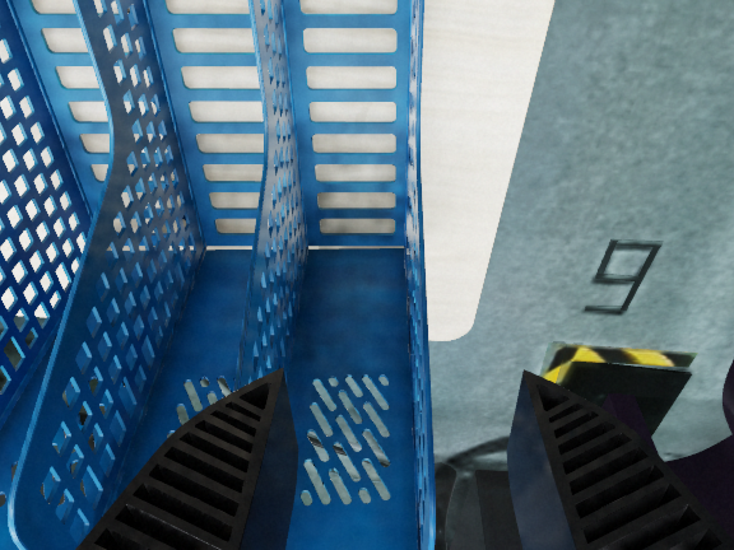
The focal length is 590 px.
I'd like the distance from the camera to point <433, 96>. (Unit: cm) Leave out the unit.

40.5

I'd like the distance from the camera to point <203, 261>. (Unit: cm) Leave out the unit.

47.9

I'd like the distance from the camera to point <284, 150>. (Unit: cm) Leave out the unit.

37.5

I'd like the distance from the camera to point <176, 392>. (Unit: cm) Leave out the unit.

37.9

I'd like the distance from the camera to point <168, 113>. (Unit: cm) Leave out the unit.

40.5

